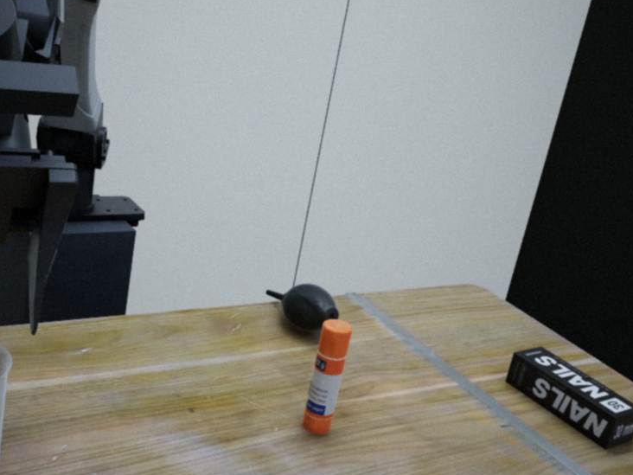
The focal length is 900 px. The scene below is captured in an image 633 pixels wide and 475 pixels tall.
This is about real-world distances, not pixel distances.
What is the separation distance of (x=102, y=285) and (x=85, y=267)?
38 millimetres

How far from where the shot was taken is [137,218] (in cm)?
122.6

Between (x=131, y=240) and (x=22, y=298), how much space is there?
15.8 cm

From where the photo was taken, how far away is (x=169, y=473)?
715 mm

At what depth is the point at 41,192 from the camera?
0.648 meters

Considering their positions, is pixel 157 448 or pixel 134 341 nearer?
pixel 157 448

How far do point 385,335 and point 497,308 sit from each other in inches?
8.38

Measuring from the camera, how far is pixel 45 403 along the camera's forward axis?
773 mm

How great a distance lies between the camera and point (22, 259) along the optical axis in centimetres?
114.3

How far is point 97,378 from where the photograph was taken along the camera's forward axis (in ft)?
2.713

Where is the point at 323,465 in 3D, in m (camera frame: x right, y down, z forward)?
(0.006, 0.195, 0.765)

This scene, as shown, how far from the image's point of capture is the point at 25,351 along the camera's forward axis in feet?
2.780

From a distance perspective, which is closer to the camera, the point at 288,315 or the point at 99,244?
the point at 288,315

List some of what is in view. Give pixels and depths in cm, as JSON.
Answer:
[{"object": "black box", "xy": [560, 393], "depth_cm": 91.8}, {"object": "orange glue stick", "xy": [322, 395], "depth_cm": 79.5}, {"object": "black air blower", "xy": [311, 298], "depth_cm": 96.8}]

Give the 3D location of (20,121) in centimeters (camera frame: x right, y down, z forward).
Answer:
(-22.3, -8.7, 67.3)

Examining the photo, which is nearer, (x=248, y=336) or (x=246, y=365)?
(x=246, y=365)

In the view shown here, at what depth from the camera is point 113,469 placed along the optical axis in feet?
2.318

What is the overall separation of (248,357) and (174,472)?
0.217 meters
